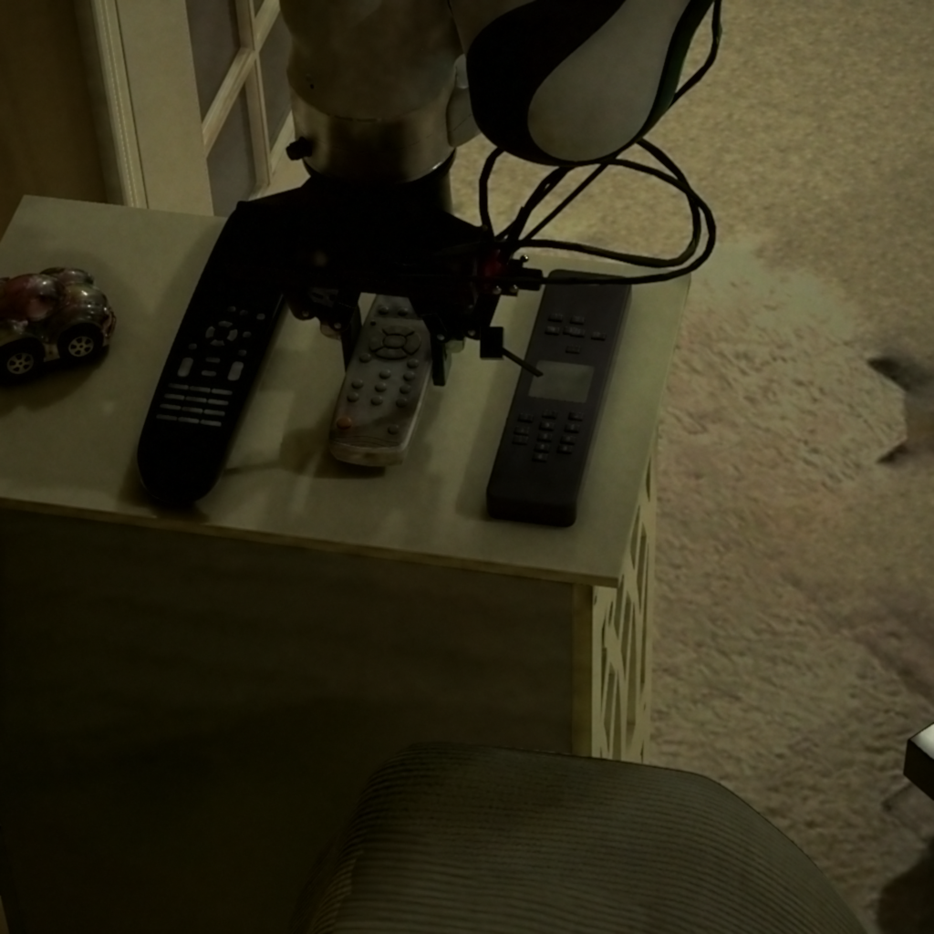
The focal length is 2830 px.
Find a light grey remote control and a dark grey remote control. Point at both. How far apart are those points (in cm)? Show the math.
Light grey remote control: at (384, 428), depth ≈ 156.9 cm
Dark grey remote control: at (558, 422), depth ≈ 158.5 cm
Gap across the image ≈ 9.7 cm
Depth gap = 158.5 - 156.9 = 1.6 cm
Distance = √(gap across the image² + depth gap²) = √(9.7² + 1.6²) = 9.8 cm
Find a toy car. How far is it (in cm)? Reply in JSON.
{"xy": [43, 324], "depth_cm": 164.2}
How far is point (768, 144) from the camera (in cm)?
297.6
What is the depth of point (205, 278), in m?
1.673
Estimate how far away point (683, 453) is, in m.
2.651
